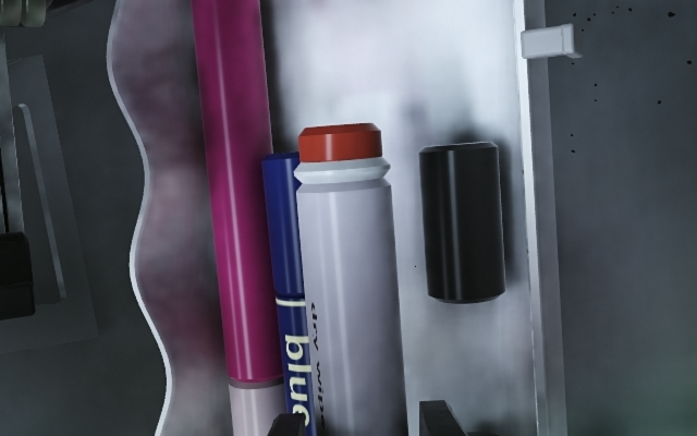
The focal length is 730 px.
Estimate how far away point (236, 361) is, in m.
0.165
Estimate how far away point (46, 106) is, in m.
0.363
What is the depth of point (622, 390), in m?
0.797
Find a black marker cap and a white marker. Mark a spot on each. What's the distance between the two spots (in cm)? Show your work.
Black marker cap: at (463, 179), depth: about 13.7 cm
White marker: at (335, 246), depth: about 11.0 cm
Difference across the image: about 2.6 cm
Depth difference = 13.7 - 11.0 = 2.7 cm
Distance = sqrt(difference across the image^2 + depth difference^2) = sqrt(2.6^2 + 2.7^2) = 3.7 cm
